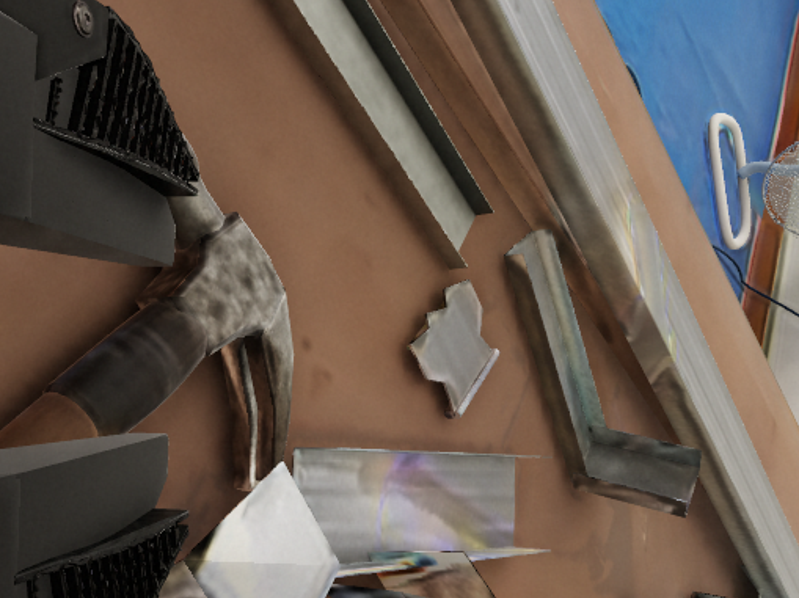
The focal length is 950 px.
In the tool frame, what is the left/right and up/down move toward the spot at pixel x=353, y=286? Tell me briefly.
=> Go 0.002 m left and 0.026 m up.
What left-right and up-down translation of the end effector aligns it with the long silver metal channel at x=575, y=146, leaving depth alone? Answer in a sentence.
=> Before approaching the long silver metal channel at x=575, y=146, the arm must first move 0.082 m right and 0.097 m up.
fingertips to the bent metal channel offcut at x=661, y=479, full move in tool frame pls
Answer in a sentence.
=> Along the gripper's own axes, the bent metal channel offcut at x=661, y=479 is offset from the fingertips by 0.124 m right, 0.066 m down and 0.322 m forward.
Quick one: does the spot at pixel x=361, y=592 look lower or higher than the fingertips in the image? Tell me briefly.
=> In the image, the spot at pixel x=361, y=592 appears lower than the fingertips.
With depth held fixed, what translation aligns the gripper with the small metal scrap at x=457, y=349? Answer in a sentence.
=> Aligning the claw with the small metal scrap at x=457, y=349 in the gripper frame takes 0.031 m right and 0.002 m up.
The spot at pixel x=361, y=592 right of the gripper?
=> Yes.
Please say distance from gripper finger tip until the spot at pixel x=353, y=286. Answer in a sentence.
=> Measured at the fingertips, my distance to the spot at pixel x=353, y=286 is 0.174 m.
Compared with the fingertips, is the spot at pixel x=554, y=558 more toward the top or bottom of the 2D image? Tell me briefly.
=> The spot at pixel x=554, y=558 is nearer the bottom of the 2D image than the fingertips.
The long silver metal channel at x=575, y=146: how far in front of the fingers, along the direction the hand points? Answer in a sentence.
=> Moving straight along its axis, the tool tip reaches the level of the long silver metal channel at x=575, y=146 after 0.259 m.
